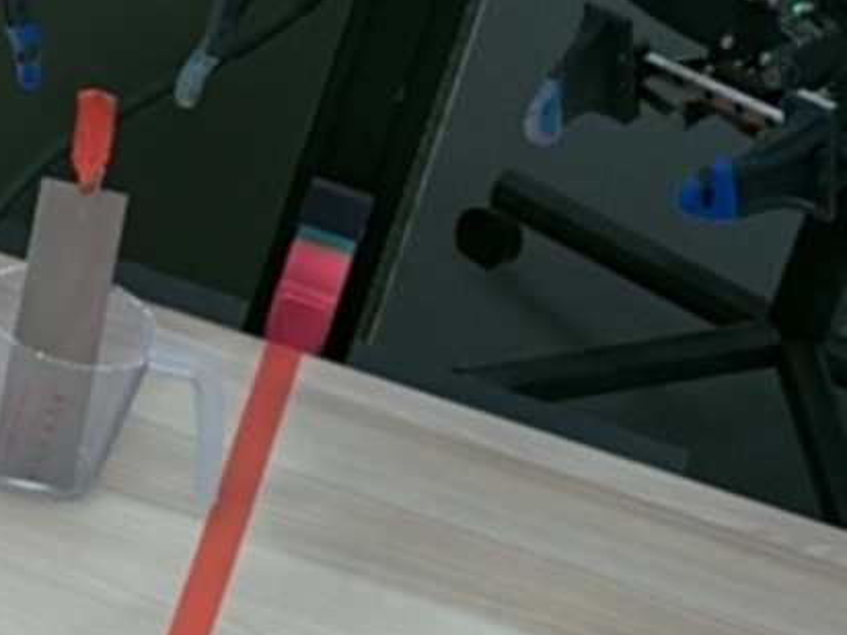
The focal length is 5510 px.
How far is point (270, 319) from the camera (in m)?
2.927
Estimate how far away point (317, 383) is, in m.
2.901
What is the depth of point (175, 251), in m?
3.598
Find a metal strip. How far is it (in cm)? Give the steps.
Location: (87, 251)
Endpoints: (35, 217), (121, 233)
Span in pixels = √((121 − 35)² + (233 − 217)²) = 87 px
Physical span ≈ 4.4 cm
Depth = focal length × physical span ÷ span in pixels = 5510 × 4.4 ÷ 87 = 278.7 cm
